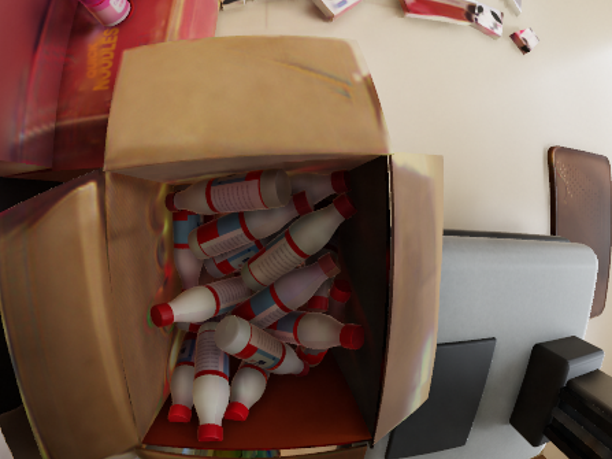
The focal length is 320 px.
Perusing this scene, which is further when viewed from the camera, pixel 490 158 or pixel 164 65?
pixel 490 158

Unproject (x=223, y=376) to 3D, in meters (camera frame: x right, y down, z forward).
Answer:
(-0.086, 0.156, 0.303)

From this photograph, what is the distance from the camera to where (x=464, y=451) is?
402mm

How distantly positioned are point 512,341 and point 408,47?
22.09 inches

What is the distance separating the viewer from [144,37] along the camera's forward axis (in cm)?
30.2

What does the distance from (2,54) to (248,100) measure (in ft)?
0.902

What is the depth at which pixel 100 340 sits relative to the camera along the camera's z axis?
0.206m

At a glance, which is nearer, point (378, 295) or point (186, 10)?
point (378, 295)

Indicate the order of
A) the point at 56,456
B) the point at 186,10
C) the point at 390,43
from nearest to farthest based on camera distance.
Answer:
the point at 56,456
the point at 186,10
the point at 390,43

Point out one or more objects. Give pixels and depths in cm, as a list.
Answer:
- boxed white bottle (241, 225): 33.3 cm

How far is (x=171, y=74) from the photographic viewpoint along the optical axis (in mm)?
223

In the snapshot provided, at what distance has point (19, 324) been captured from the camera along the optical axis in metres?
0.147

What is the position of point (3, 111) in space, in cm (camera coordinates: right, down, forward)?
(-29.9, -13.2, 19.9)

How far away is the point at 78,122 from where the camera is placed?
0.300 meters

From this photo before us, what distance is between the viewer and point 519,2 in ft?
1.778

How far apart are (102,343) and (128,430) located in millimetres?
99

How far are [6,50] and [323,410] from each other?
0.521m

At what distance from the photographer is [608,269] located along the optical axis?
0.624 metres
